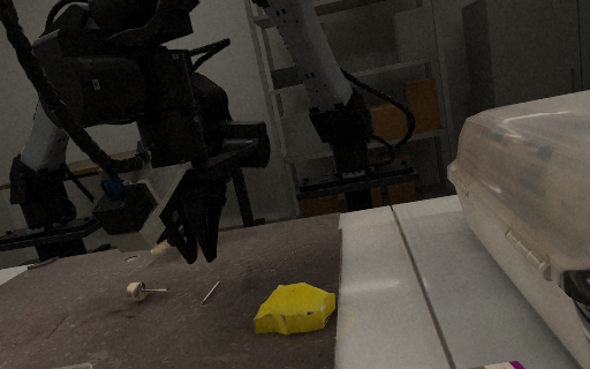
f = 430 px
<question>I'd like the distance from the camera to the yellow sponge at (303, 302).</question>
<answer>about 35.0 cm</answer>
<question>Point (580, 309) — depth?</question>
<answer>about 22.1 cm</answer>
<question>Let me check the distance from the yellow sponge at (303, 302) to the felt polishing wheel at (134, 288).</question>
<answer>about 21.6 cm</answer>
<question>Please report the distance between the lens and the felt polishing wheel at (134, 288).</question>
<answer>about 46.4 cm</answer>
